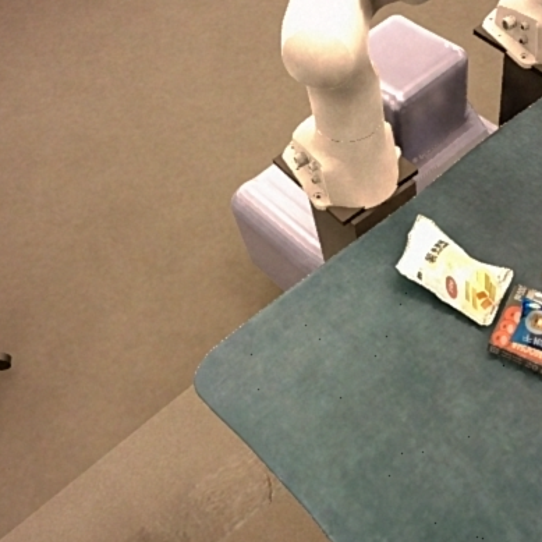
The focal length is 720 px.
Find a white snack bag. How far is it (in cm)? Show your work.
Pixel: (436, 254)
Endpoints: (407, 242), (501, 300)
Span in the image = √((501 - 407)² + (300 - 242)²) = 110 px
Real span ≈ 17.1 cm
Depth = focal length · real span / span in the image = 720 · 17.1 / 110 = 111.9 cm
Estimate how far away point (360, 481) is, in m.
0.981
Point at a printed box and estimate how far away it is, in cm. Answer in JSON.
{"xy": [499, 336], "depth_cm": 104.7}
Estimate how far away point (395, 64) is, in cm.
137.1
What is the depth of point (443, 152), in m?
1.503
